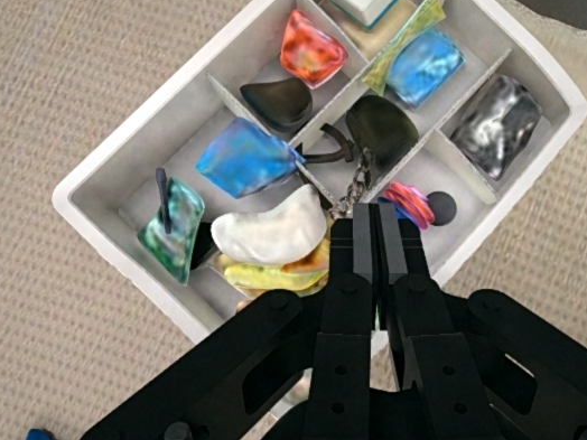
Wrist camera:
the blue packet at (257,155) side-to-side offset from the fingertips (centimeters) = left 4.8
remaining fingertip advance to the red packet at (308,57) (centimeters) = 11.4
lateral gap from the fingertips to the red packet at (308,57) (centimeters) = left 2.5
sideways alignment to the black silver packet at (518,111) (centimeters) = right 8.4
measured depth of the black silver packet at (518,111) (centimeters) = 28.7
the green packet at (159,241) left-right offset from the fingertips (centimeters) = left 9.2
TCP to the blue packet at (257,155) along tool axis (centimeters) = 7.5
